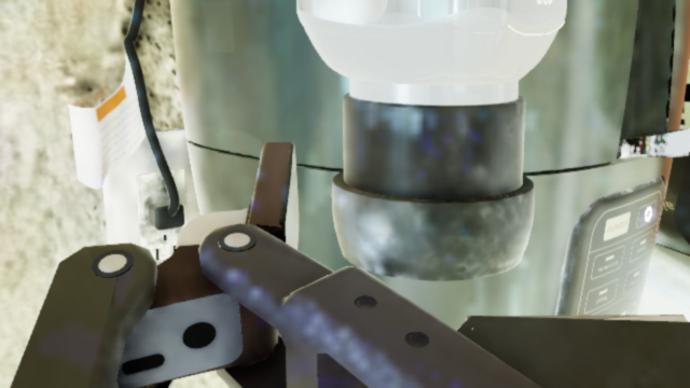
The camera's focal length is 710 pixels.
1. checking depth order, the point at 413,237 or the point at 305,387 nearer the camera?
point at 305,387
2. Now find how far the point at 305,387 is from the point at 218,248. Answer in cm. Leave out the unit.
2.6
3. Nearer to camera: the point at 603,247, or the point at 218,248?
point at 218,248
4. What's the camera's distance to the point at 80,193, in cm? Leave out the unit.
46.0
5. Tell me if the point at 191,201 is farther away than the point at 329,246.
yes
6. Based on this photo, what's the distance between the point at 80,193 and the point at 329,246, in cm? Leave out the unit.
22.0
